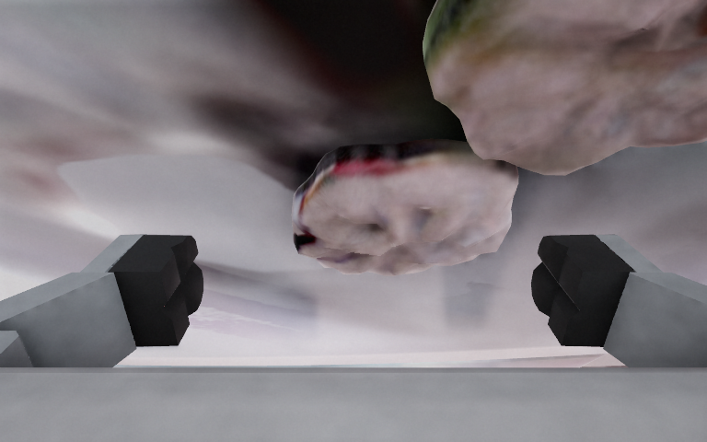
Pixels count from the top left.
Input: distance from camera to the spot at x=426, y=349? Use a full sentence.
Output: The spot at x=426, y=349 appears at a camera distance of 36.9 cm.
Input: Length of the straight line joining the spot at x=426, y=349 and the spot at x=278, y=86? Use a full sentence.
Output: The spot at x=426, y=349 and the spot at x=278, y=86 sit about 32.3 cm from each other.
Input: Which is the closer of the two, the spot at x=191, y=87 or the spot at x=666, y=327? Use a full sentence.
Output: Between the spot at x=666, y=327 and the spot at x=191, y=87, the nearer to the camera turns out to be the spot at x=666, y=327.
